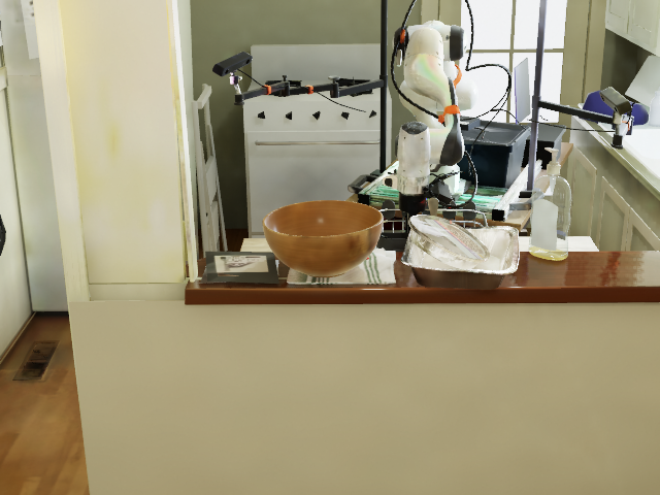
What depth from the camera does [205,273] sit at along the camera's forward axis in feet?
7.603

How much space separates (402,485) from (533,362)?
1.501 ft

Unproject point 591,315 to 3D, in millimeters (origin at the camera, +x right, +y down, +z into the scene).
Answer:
(610, 158, 2290)

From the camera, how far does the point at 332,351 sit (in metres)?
2.327

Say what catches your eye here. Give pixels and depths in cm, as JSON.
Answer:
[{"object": "dark grey rectangle", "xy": [259, 265], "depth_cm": 232.9}, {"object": "clear pump bottle", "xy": [557, 192], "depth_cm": 232.8}, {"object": "wooden bowl", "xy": [325, 223], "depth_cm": 241.7}]

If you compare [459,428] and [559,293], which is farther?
[459,428]

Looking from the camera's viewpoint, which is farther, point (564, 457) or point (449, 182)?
point (449, 182)

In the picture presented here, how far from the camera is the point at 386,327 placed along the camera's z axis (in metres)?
2.304

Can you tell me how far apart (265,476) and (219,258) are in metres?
0.563

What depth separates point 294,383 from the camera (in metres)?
2.357

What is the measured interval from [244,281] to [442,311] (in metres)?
0.466

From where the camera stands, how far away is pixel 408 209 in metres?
2.620

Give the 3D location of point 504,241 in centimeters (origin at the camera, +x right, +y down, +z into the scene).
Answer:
(42.9, -1.4, 241.1)

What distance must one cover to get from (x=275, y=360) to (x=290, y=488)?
1.175ft

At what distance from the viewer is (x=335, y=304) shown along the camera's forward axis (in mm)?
2285

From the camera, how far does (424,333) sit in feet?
7.576

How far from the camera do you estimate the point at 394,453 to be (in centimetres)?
242.3
